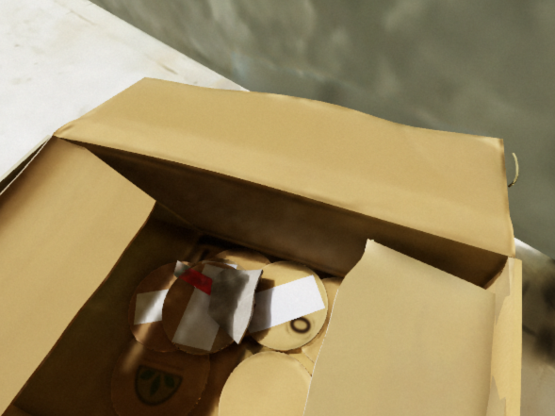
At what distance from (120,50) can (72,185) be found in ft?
0.885

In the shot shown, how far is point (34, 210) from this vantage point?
0.200 meters

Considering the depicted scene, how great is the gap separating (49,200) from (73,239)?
0.027 metres

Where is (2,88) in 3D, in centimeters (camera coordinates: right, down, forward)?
(-27.8, -12.4, 38.6)

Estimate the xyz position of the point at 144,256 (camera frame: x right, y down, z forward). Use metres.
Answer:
(-0.092, 0.031, 0.276)

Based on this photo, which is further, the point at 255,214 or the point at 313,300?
the point at 313,300

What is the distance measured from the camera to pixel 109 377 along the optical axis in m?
0.239

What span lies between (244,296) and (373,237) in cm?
9.3

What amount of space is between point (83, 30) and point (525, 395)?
534mm

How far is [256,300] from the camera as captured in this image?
0.251 meters

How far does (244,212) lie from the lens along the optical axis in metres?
0.225

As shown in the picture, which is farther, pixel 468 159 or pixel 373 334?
pixel 468 159

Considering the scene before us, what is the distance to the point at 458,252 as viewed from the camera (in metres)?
0.174

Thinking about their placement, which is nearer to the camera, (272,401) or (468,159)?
(468,159)

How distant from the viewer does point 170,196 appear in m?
0.243

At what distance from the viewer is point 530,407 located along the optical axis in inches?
8.77

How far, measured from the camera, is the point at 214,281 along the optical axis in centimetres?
24.7
